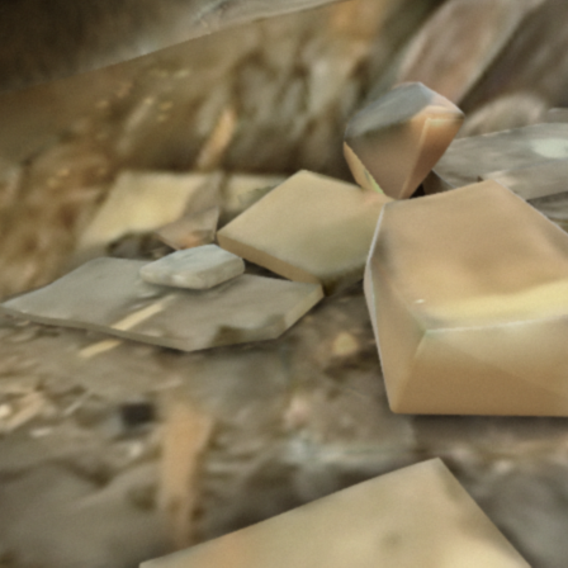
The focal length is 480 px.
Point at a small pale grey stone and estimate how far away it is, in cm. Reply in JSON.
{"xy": [187, 274], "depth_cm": 14.0}
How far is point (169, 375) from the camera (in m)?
0.120
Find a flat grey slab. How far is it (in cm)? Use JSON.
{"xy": [119, 302], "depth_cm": 15.1}
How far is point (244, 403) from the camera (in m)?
0.105
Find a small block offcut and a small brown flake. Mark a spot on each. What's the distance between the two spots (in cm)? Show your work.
Small block offcut: pixel (438, 266), depth ≈ 8.3 cm
Small brown flake: pixel (184, 237), depth ≈ 18.2 cm
Difference in the image plane ≈ 6.9 cm
Depth difference = 18.2 - 8.3 = 9.9 cm
Distance = sqrt(difference in the image plane^2 + depth difference^2) = sqrt(6.9^2 + 9.9^2) = 12.1 cm
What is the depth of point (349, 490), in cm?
6.6
